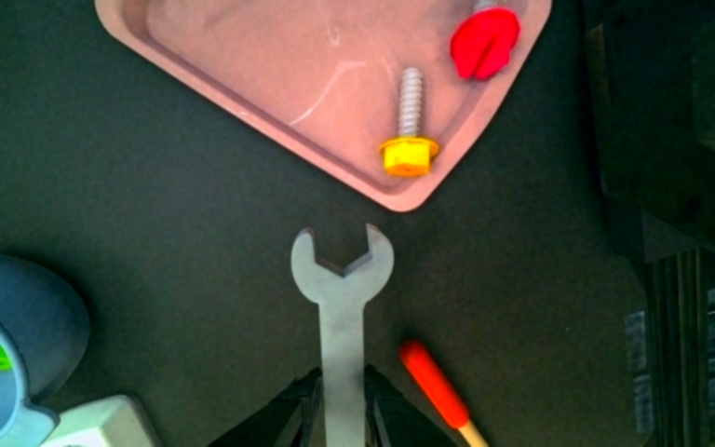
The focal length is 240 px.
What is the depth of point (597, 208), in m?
0.167
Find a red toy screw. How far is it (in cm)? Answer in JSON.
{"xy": [495, 28], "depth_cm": 11.5}
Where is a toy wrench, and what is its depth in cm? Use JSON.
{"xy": [339, 285], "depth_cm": 10.2}
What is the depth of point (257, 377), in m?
0.195
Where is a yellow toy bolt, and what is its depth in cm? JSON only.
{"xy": [416, 155], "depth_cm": 12.7}
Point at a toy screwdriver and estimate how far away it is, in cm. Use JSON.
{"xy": [438, 383], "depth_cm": 17.5}
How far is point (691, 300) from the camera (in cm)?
16.7
